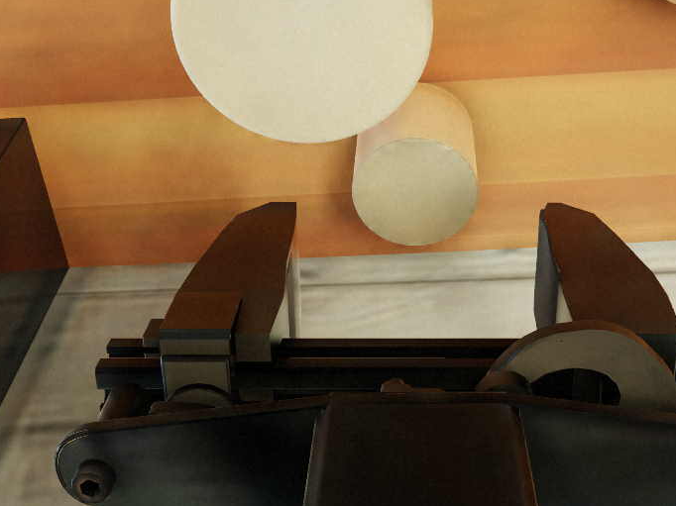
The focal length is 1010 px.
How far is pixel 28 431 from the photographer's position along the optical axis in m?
0.230

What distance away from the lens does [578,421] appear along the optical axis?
0.457 feet

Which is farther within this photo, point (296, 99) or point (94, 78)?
point (94, 78)

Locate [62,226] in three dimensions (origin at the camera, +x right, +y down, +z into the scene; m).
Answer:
(-0.073, -0.007, 0.276)

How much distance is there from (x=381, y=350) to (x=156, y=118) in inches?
4.59

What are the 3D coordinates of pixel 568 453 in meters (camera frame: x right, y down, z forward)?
(0.032, 0.028, 0.142)

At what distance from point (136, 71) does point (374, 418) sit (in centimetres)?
14.1

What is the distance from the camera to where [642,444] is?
14.0 cm

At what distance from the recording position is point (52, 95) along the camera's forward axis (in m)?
0.254

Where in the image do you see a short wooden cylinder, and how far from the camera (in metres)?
[426,157], 0.223 metres

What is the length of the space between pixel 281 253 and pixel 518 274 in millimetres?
100

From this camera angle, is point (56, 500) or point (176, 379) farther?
point (56, 500)

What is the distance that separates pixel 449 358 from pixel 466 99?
0.104 m

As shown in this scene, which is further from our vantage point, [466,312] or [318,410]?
[466,312]

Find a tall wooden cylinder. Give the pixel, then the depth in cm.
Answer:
(277, 5), 11.0 cm

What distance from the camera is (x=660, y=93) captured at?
9.55 inches

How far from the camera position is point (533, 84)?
0.243 meters

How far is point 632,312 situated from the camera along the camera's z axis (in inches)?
6.10

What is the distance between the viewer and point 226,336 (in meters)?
0.155
